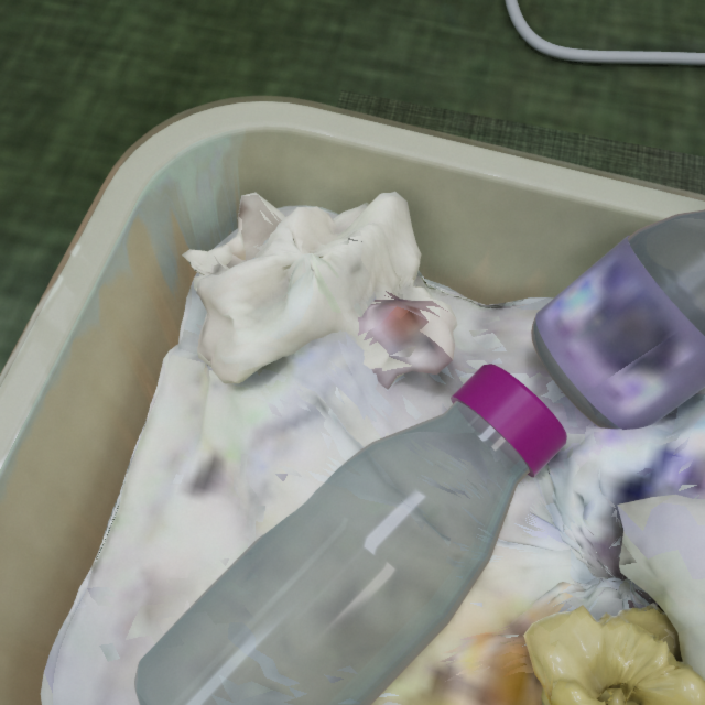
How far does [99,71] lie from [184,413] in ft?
1.942

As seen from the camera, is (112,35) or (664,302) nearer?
(664,302)

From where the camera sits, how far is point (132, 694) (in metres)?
0.249

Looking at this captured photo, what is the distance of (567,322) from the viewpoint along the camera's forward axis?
0.267 metres

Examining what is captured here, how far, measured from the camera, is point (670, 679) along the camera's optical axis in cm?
21.6

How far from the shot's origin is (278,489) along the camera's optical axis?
257 mm

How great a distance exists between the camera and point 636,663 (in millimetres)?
222

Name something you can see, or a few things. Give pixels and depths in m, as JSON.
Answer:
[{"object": "crumpled tissue", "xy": [336, 263], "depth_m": 0.266}, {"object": "translucent bottle", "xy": [380, 552], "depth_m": 0.236}]

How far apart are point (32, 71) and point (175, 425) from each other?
611 mm

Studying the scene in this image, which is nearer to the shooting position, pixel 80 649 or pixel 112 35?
pixel 80 649

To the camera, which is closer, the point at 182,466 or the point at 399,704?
the point at 399,704

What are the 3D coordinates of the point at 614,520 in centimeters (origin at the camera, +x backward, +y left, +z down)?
(-25.6, -7.7, 4.9)

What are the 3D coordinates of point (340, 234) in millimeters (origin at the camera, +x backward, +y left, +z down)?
(-293, 4, -40)

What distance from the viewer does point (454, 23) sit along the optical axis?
82.6 cm

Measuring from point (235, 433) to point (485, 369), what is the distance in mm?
80

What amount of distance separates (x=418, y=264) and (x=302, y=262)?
0.149ft

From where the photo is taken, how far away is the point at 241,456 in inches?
10.68

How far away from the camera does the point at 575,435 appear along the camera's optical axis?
0.274 m
